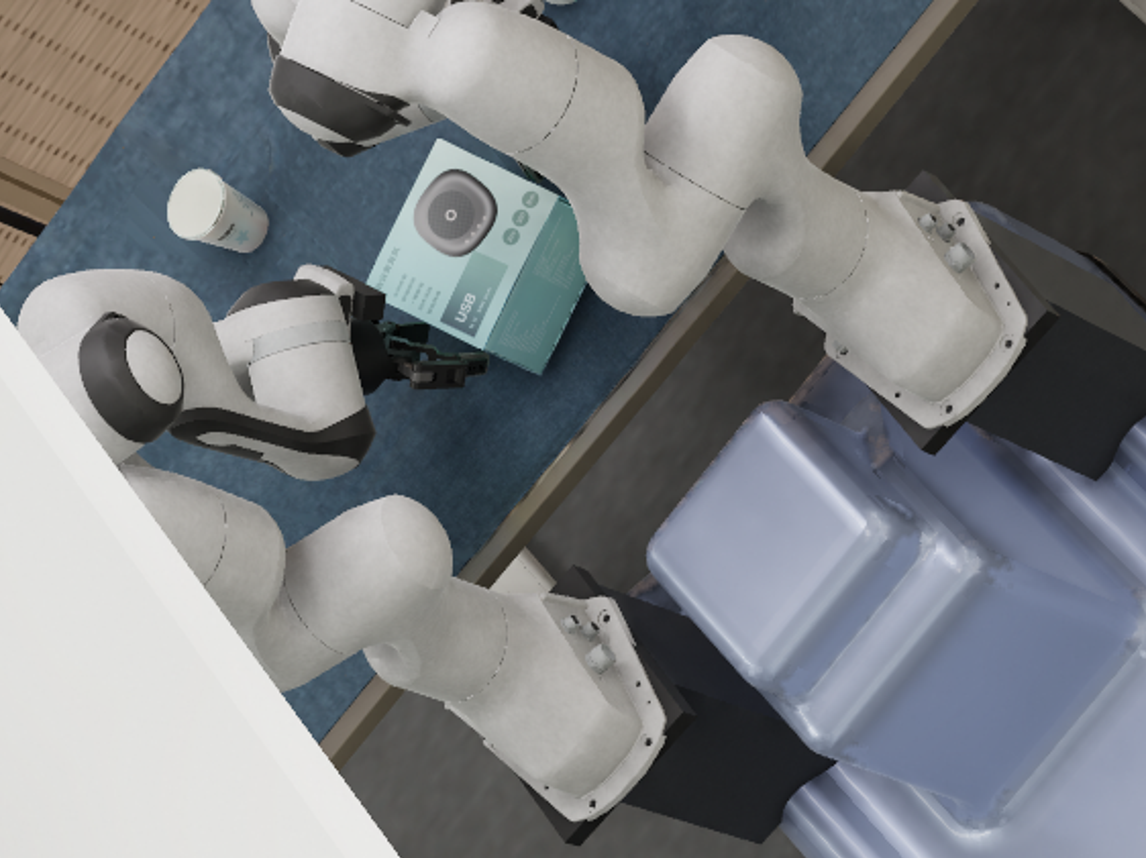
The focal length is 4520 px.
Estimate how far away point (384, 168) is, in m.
4.531
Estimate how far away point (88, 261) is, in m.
4.751
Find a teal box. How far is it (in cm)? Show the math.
Pixel: (480, 229)
Opposite edges: (399, 212), (578, 301)
Span in the image = sqrt((578 - 399)^2 + (301 - 212)^2) = 200 px
Real span ≈ 19.7 cm
Distance = focal length * real span / span in the image = 4520 * 19.7 / 200 = 445.2 cm
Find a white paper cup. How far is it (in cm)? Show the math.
Pixel: (235, 217)
Opposite edges: (173, 187), (256, 248)
Span in the image = sqrt((256 - 173)^2 + (248 - 187)^2) = 103 px
Real span ≈ 10.5 cm
Distance = focal length * real span / span in the image = 4520 * 10.5 / 103 = 460.8 cm
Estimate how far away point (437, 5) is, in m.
3.681
